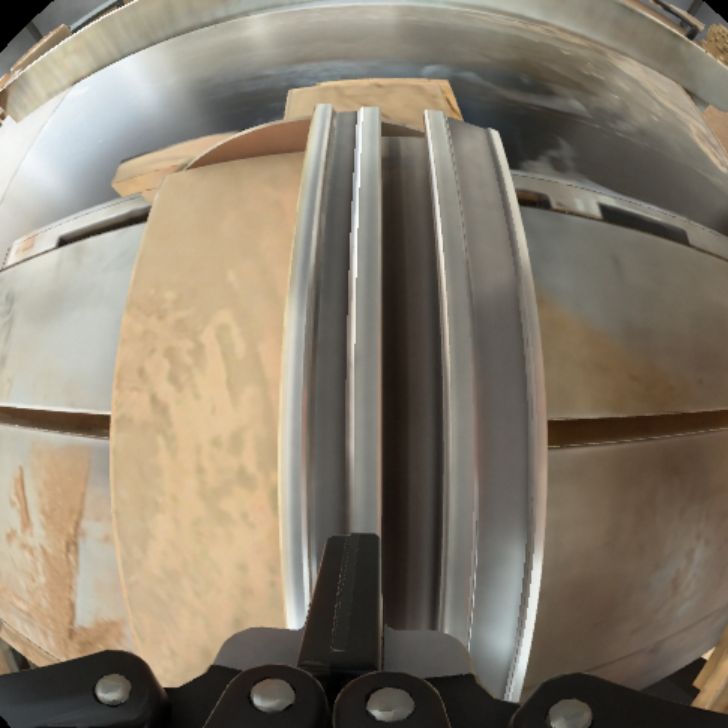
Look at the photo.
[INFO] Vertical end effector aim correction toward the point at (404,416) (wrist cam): Up.
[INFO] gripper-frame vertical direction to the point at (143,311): Up.
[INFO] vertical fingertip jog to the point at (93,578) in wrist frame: Down: 0.096 meters.
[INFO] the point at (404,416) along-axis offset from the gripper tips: 0.047 meters.
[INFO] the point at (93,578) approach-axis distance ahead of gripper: 0.068 meters.
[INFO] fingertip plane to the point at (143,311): 0.076 meters.
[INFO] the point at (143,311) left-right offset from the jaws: Left: 0.109 meters.
